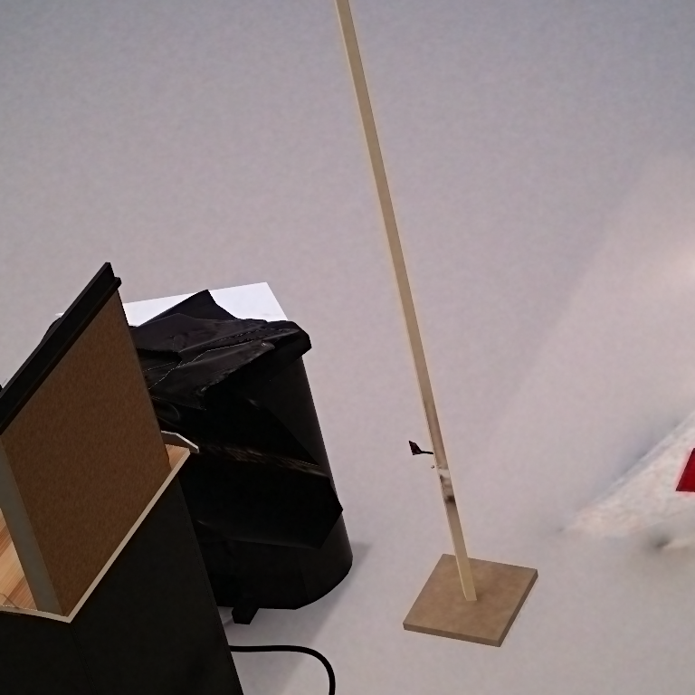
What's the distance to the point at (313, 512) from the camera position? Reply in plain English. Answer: 13.9 feet, roughly.
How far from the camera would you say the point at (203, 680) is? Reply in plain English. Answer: The depth is 13.5 feet.
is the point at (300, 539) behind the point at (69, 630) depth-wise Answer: Yep.
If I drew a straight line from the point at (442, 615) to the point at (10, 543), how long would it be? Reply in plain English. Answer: Just about 2.7 feet.
